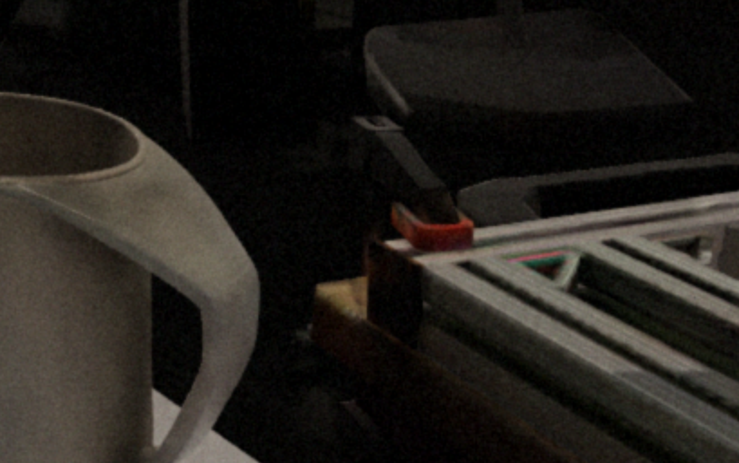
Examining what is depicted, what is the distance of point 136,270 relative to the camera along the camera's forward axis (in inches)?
13.96

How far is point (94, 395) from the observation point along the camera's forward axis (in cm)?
34.9

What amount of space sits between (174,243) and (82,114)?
6.7cm

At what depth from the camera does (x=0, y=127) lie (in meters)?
0.395

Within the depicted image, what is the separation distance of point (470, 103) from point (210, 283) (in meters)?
1.918

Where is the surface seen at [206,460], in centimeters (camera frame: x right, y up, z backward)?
(-6.2, -8.7, -58.6)

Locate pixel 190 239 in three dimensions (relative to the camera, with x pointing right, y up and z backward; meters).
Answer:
(-0.040, -0.002, -0.342)

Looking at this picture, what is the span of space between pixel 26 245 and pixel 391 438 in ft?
1.298

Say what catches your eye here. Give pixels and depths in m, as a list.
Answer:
- cream mug (42, 425): 0.342 m

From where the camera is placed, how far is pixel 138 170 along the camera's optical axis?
0.347 metres

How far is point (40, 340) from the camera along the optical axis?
0.336 meters

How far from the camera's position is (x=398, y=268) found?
642 millimetres

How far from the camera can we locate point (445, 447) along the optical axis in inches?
26.05

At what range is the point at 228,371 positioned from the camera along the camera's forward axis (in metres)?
0.342

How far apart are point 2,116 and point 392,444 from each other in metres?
0.350
